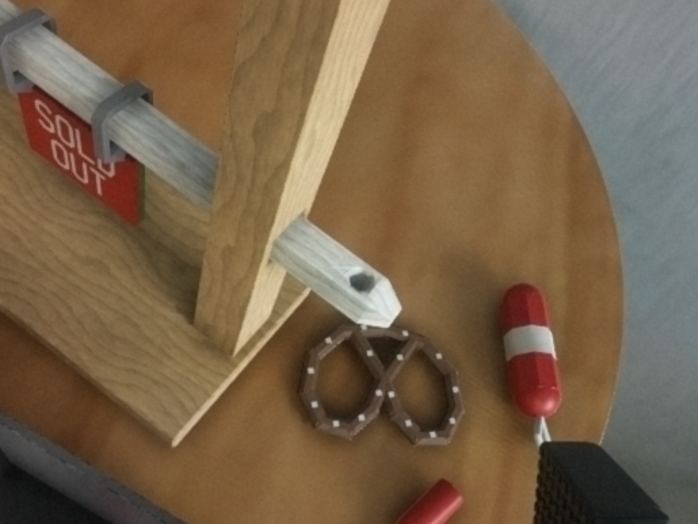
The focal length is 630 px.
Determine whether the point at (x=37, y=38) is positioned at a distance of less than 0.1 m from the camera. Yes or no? no
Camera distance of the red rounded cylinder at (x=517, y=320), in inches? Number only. 12.3
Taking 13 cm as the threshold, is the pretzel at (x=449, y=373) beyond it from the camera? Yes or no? yes
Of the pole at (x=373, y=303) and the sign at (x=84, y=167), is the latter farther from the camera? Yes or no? yes
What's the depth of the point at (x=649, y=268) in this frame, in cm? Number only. 62.6
